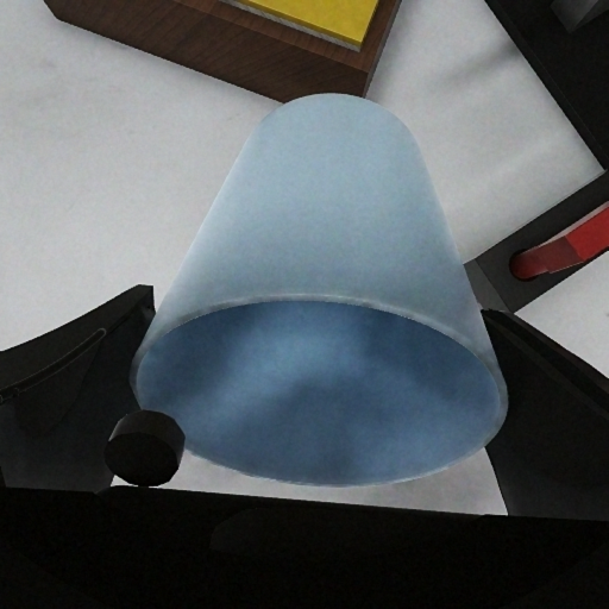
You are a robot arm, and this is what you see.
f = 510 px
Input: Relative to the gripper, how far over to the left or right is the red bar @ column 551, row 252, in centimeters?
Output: 7.0 centimeters to the right
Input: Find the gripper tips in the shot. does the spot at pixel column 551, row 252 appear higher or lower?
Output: higher
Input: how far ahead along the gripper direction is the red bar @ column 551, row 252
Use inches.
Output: roughly 1.6 inches
